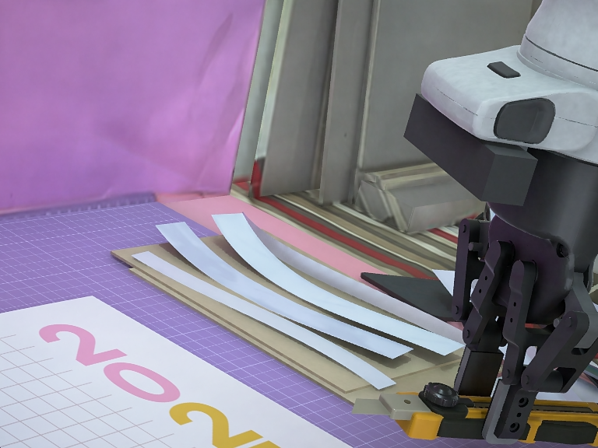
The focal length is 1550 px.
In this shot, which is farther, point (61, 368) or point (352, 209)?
point (352, 209)

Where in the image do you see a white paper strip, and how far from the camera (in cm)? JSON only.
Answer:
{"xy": [258, 256], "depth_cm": 111.0}

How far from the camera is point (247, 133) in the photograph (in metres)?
1.293

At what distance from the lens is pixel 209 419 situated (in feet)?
2.848

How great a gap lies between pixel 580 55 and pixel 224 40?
473 millimetres

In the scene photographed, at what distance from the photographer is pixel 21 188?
1.086 metres

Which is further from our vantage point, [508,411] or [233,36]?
[233,36]

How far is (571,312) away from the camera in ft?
2.614

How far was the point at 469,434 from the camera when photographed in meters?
0.862

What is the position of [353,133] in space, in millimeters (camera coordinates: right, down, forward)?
(47, -77, 1316)

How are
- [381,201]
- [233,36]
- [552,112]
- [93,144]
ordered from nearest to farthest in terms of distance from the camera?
[552,112] < [93,144] < [233,36] < [381,201]

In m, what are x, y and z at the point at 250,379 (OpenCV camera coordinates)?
(-0.029, 0.094, 0.936)

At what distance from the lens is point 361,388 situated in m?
0.958

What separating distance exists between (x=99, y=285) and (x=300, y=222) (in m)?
0.272

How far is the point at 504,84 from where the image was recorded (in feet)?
2.542

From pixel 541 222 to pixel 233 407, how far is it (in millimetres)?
213

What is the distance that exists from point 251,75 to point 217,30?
0.062 meters

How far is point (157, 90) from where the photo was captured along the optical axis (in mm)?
1160
